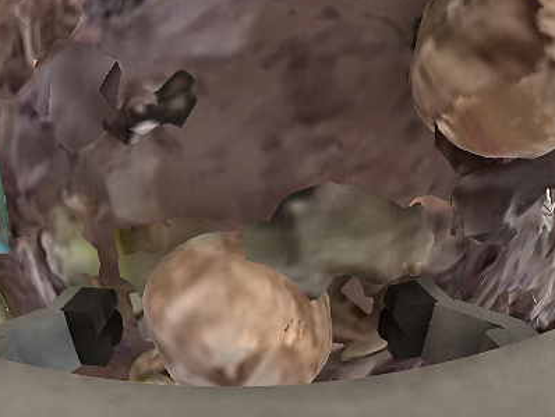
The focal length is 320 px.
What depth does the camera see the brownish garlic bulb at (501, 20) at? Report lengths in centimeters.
roughly 4.2 cm
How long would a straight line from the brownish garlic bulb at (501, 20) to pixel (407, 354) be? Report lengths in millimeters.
roughly 82 mm
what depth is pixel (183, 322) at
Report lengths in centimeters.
roughly 6.1 cm
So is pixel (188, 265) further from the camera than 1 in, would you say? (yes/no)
yes
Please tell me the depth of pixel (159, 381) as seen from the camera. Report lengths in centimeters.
roughly 8.9 cm
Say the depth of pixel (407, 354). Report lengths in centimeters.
roughly 7.8 cm
